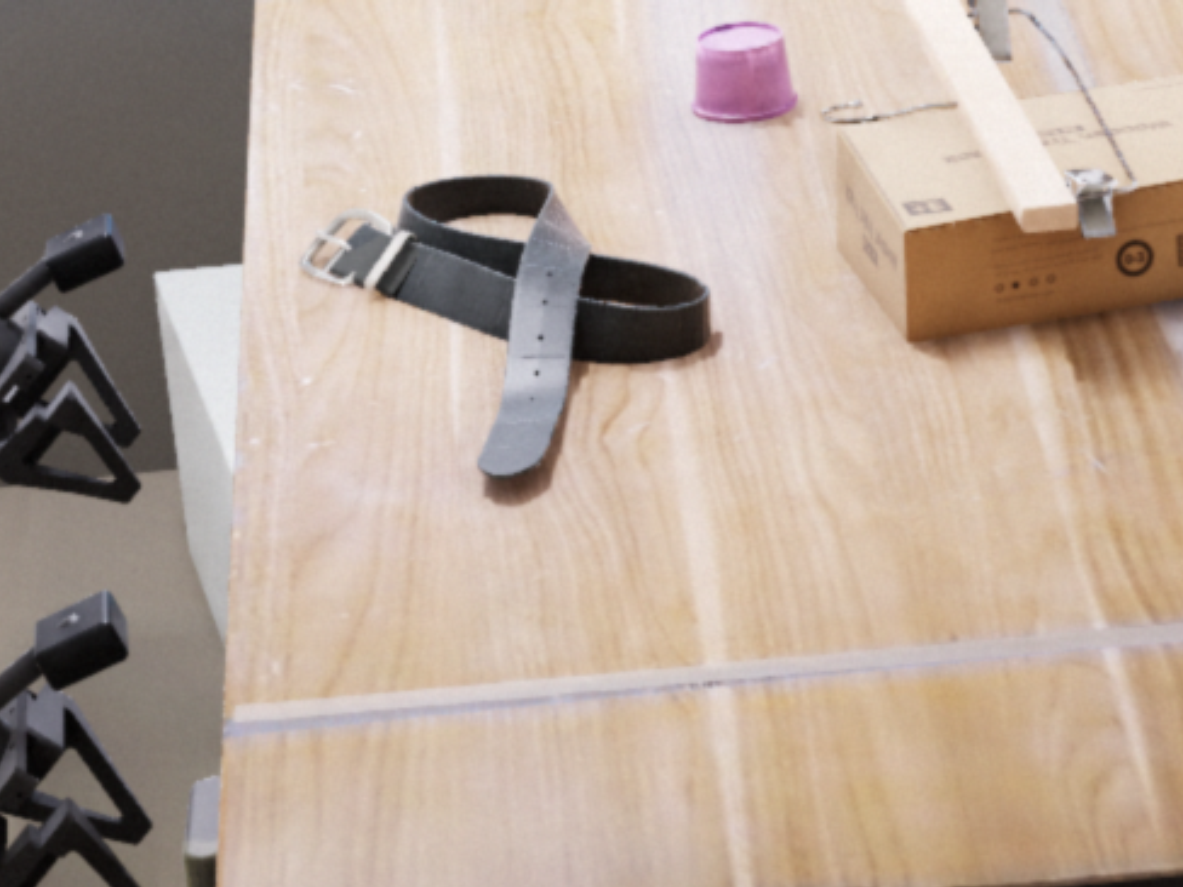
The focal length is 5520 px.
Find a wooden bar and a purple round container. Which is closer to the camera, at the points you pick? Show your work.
Wooden bar: pixel (1031, 195), depth ≈ 270.8 cm
Purple round container: pixel (738, 54), depth ≈ 307.1 cm
Depths: 270.8 < 307.1
Closer to the camera: wooden bar
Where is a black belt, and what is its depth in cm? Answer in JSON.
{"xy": [527, 279], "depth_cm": 280.2}
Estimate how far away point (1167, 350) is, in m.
2.73
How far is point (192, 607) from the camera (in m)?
4.71
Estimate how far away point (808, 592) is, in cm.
251.9
